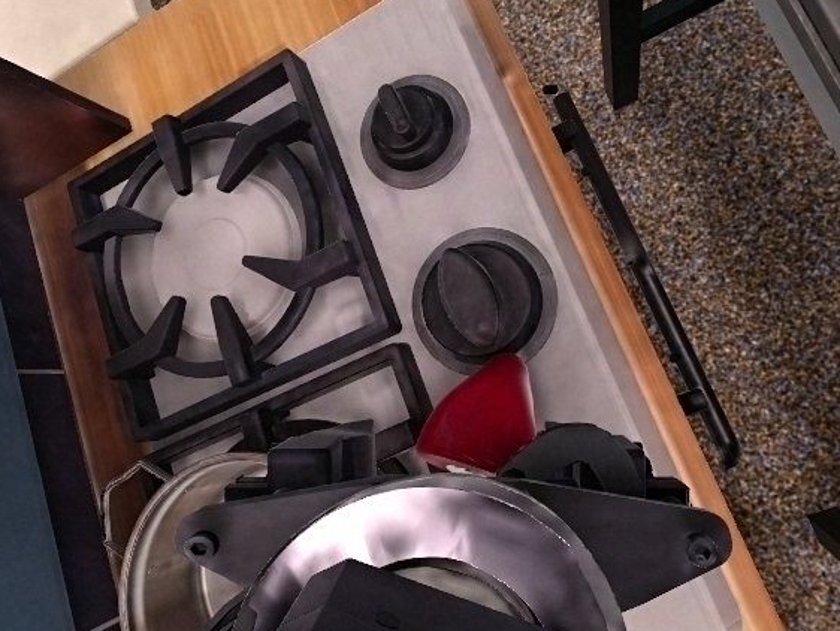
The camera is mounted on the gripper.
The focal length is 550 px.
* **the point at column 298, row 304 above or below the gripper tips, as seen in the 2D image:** Above.
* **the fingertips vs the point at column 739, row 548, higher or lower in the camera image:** Higher.
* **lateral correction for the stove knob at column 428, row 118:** Left: 0.5 in.
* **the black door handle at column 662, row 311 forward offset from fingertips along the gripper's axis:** 3.7 in.
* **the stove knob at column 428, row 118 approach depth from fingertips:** 1.8 in.
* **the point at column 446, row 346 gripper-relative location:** Left: 0.2 in, up: 1.2 in, forward: 1.6 in.
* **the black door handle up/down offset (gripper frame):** Up: 1.8 in.
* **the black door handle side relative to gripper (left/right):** Right.
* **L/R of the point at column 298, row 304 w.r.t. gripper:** Left.
